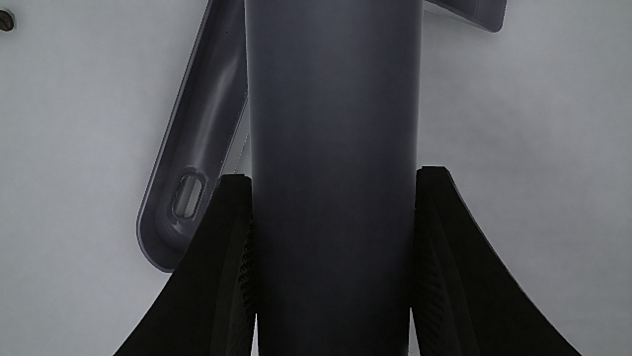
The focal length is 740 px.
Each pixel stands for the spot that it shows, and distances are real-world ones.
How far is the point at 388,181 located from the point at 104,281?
0.268 m

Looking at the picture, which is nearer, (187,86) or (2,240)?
(187,86)

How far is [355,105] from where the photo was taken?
0.370 ft

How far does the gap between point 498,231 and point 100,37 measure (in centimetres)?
20.4

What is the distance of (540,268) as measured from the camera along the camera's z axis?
1.082ft

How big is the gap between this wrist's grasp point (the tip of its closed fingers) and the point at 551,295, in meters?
0.214

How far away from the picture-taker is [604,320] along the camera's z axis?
32.7 centimetres

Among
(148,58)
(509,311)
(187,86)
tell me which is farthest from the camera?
(148,58)

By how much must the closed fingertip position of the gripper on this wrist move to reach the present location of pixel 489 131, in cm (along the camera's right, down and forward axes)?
(7.3, -2.6, 18.2)

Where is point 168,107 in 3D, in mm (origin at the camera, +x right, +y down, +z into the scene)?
(-69, -33, 348)

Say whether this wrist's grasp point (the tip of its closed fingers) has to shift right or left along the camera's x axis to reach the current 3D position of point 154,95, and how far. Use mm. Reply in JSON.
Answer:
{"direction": "left", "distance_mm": 79}

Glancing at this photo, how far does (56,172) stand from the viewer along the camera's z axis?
1.170 ft

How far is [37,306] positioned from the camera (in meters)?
0.362

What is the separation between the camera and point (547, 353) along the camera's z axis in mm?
99

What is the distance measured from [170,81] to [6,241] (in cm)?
11.3

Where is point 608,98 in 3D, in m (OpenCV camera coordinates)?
(0.127, -0.034, 0.322)

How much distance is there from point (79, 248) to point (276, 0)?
276 millimetres

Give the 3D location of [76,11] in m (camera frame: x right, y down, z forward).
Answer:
(-0.113, -0.078, 0.351)

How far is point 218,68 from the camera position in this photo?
1.093 ft

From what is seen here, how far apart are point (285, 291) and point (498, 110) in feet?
0.742

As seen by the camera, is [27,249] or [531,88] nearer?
[531,88]

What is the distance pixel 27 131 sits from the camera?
1.173 ft

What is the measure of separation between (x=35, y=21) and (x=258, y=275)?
0.891 feet

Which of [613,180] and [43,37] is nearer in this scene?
[613,180]

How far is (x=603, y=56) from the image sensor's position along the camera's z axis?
0.322 m

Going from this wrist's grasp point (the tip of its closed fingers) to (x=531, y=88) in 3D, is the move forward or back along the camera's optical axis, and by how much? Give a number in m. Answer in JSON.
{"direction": "forward", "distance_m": 0.179}

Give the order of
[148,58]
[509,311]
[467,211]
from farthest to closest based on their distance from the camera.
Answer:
[148,58], [467,211], [509,311]
